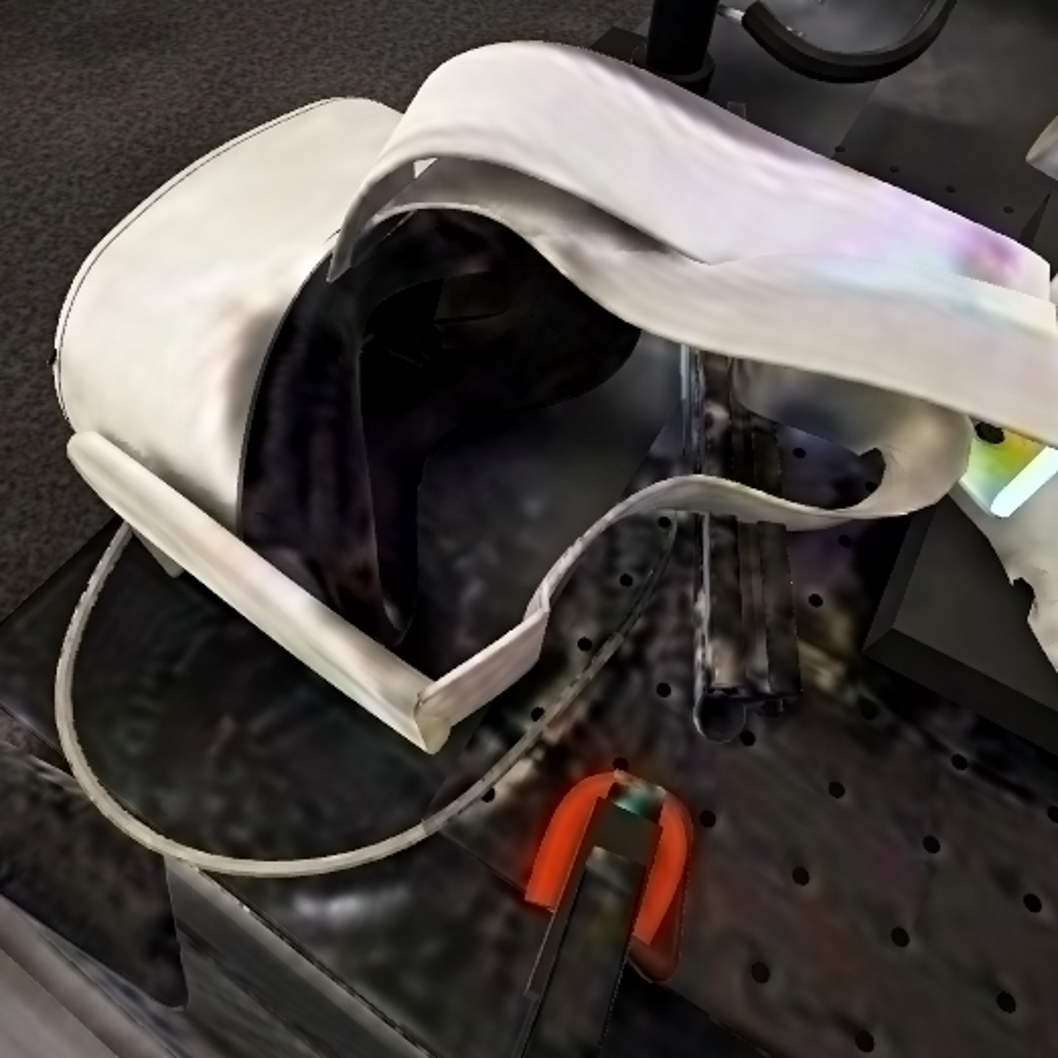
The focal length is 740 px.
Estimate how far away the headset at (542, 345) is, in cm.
16.4
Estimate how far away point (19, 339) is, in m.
1.265
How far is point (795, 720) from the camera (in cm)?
20.6
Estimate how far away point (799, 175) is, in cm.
15.6
